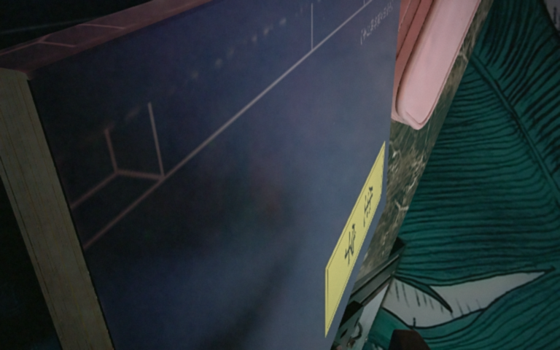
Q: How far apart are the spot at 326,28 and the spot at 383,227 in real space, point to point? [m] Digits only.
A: 0.374
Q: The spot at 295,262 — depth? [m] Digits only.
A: 0.114
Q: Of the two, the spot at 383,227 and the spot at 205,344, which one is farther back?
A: spot at 383,227
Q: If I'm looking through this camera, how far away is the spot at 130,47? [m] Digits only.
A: 0.047
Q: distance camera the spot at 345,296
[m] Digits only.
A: 0.185
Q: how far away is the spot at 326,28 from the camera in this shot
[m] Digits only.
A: 0.106
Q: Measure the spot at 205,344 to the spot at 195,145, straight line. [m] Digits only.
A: 0.033
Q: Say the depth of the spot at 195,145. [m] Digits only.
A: 0.061
